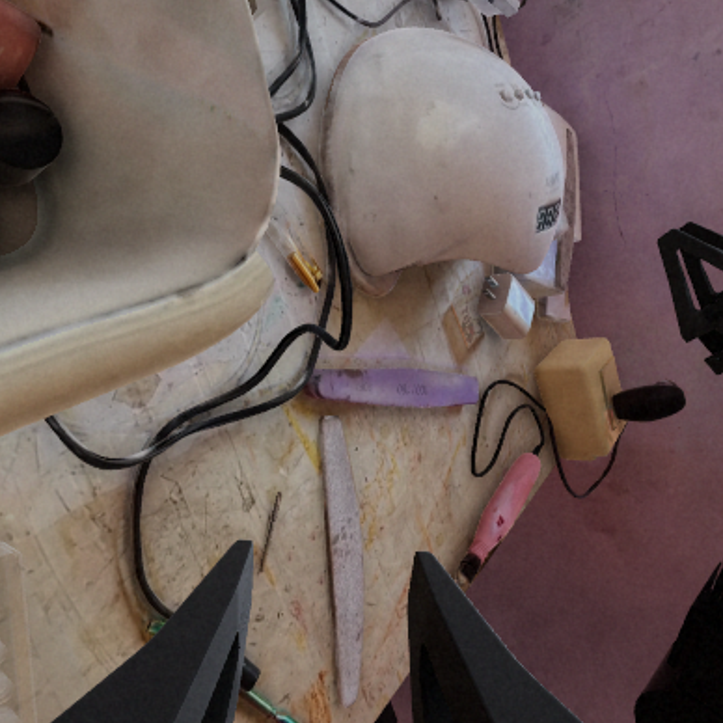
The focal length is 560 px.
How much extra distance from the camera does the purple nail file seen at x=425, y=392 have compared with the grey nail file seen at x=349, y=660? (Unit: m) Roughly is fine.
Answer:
0.05 m
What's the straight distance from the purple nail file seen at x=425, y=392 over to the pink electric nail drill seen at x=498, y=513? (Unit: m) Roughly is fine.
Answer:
0.13 m
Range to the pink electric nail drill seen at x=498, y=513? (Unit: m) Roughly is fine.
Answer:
0.45 m
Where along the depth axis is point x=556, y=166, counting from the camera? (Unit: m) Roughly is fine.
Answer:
0.36 m
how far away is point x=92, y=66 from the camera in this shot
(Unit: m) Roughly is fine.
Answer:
0.18 m
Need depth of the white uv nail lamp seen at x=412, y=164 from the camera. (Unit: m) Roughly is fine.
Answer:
0.32 m
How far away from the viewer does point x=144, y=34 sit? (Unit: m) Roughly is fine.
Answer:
0.17 m
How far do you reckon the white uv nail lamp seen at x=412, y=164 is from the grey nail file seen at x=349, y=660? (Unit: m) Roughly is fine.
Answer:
0.29 m
